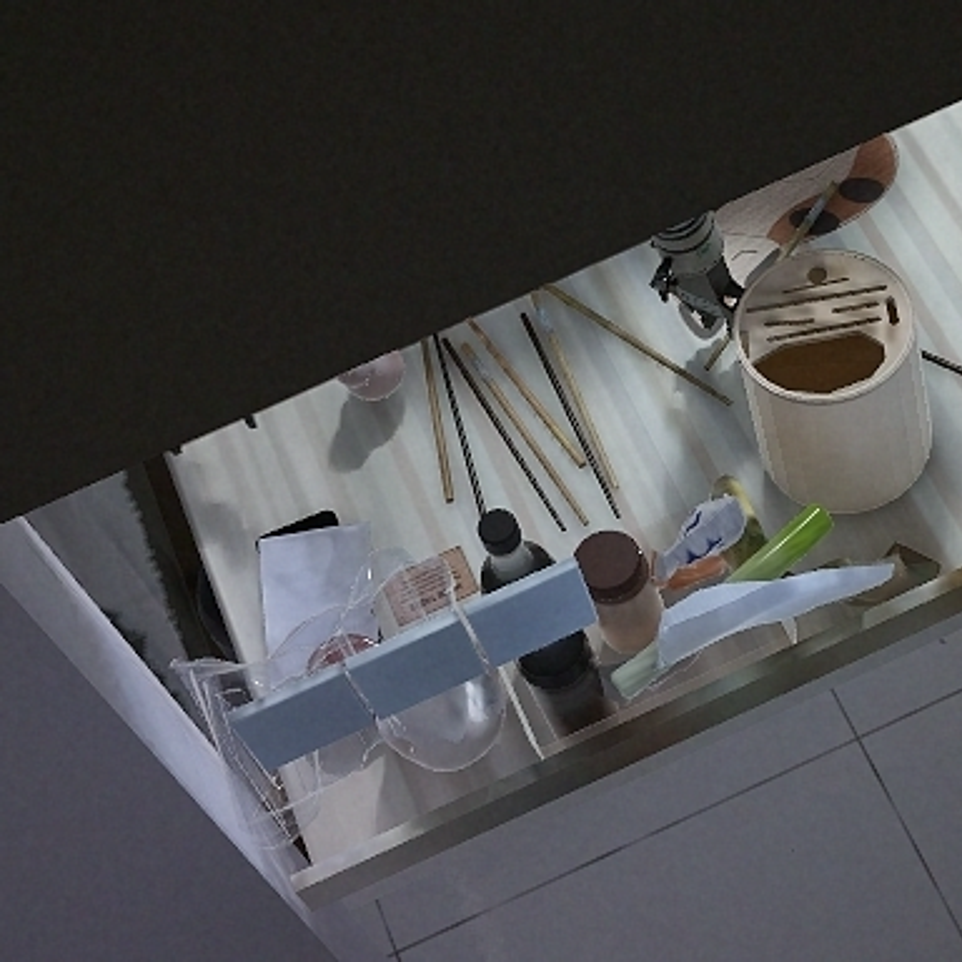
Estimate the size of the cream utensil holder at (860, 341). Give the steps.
Real size ≈ 24.0 cm
Edges: (809, 250), (861, 510)
Size in the image = √((861 − 809)² + (510 − 250)²) = 265 px
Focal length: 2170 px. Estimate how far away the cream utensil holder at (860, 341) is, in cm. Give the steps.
Depth = focal length × real size / size in the image = 2170 × 24.0 / 265 = 196.5 cm
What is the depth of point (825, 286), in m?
1.815
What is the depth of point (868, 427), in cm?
180.7
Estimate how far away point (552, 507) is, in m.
1.976
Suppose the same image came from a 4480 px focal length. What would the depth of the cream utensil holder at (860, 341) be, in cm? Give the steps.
Depth = focal length × real size / size in the image = 4480 × 24.0 / 265 = 405.7 cm
